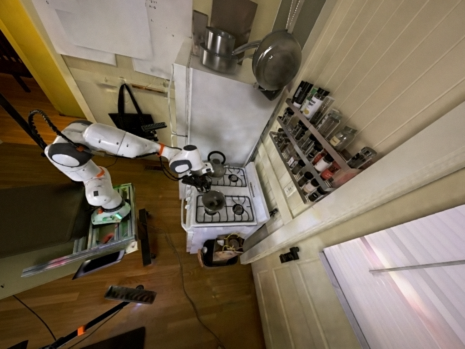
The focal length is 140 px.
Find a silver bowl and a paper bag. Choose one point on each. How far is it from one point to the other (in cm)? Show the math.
Silver bowl: pixel (205, 196), depth ≈ 105.2 cm
Paper bag: pixel (225, 249), depth ≈ 112.1 cm
Offset in the image plane ≈ 46.1 cm
Depth offset = 112.1 - 105.2 = 6.9 cm
Distance = sqrt(offset in the image plane^2 + depth offset^2) = sqrt(46.1^2 + 6.9^2) = 46.6 cm
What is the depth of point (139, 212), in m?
1.668
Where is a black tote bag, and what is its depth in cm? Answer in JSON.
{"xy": [132, 120], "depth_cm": 175.2}
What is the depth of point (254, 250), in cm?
136.2
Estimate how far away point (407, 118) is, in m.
0.438
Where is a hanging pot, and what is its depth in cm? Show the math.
Pixel: (284, 43)
Edge pixels: (258, 44), (300, 46)
Size in pixels = sqrt((300 - 258)^2 + (46 - 44)^2) = 42 px
Actual size ≈ 19.5 cm
Distance from the camera = focal length * actual size / size in pixels = 140 * 19.5 / 42 = 65.0 cm
